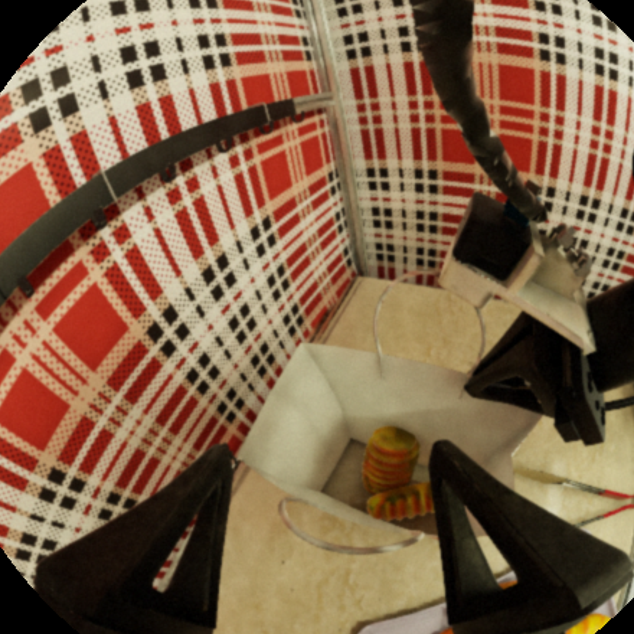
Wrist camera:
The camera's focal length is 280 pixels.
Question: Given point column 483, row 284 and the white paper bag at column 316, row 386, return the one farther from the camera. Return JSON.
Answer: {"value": "white paper bag at column 316, row 386"}

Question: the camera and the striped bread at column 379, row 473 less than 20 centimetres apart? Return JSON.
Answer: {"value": false}

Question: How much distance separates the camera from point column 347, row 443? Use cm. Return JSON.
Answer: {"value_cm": 42.7}

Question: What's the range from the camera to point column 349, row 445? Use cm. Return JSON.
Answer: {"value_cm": 42.3}

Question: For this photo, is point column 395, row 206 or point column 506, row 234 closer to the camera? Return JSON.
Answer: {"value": "point column 506, row 234"}

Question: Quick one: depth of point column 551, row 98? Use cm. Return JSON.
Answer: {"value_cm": 25.4}

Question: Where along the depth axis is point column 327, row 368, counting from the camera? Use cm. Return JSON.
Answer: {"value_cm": 26.8}

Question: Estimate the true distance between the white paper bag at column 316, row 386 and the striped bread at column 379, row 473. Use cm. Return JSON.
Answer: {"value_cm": 14.3}

